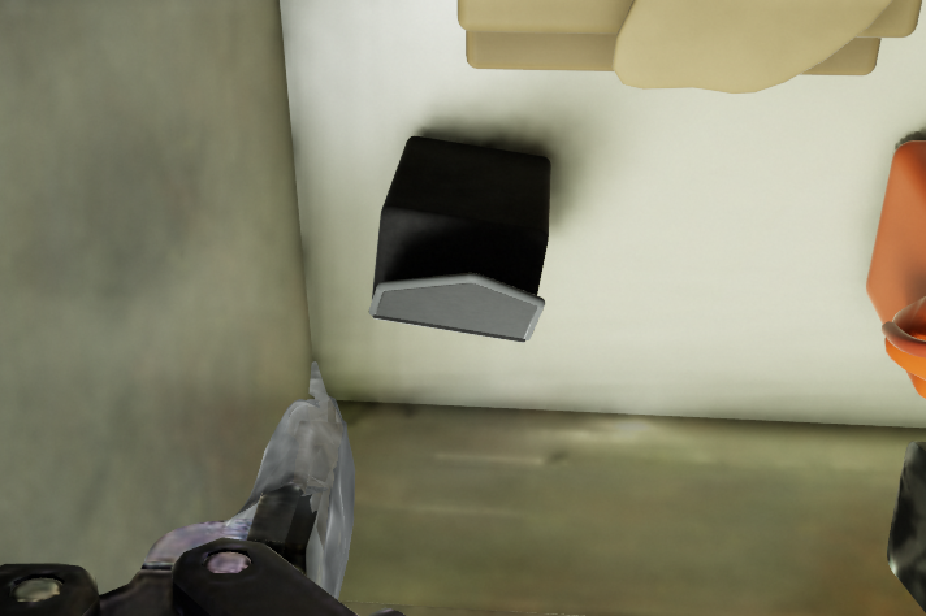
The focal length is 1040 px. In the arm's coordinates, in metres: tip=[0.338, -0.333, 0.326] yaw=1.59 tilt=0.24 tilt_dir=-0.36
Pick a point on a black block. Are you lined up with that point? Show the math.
Black block: at (459, 237)
Where the gripper would land: (584, 25)
Error right in the image ≈ -0.040 m
Error up in the image ≈ -0.057 m
Image right, in the arm's axes = (cos(yaw), sin(yaw)) = (cos(1.59), sin(1.59)) = (-0.019, 1.000)
Image up, in the arm's axes = (-sin(yaw), cos(yaw)) = (-1.000, -0.019)
Move = error right × image right + error up × image up = -0.040 × (-0.019, 1.000) + (-0.057) × (-1.000, -0.019) = (0.058, -0.039) m
Target = tip + move = (0.338, -0.333) + (0.058, -0.039) = (0.396, -0.372) m
Length of the move = √(0.058² + (-0.039)²) = 0.070 m
Lined up (within 0.02 m)? 0.070 ≥ 0.02, so no
